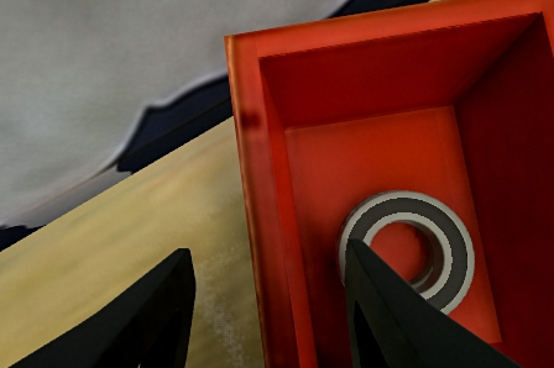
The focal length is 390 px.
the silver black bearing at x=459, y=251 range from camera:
159 mm
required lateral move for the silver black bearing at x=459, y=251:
Right
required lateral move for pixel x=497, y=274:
Right
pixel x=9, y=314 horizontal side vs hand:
Left
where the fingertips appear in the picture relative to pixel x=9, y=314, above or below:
Above
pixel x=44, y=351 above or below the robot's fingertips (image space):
Below
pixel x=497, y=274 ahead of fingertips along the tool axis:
51 mm
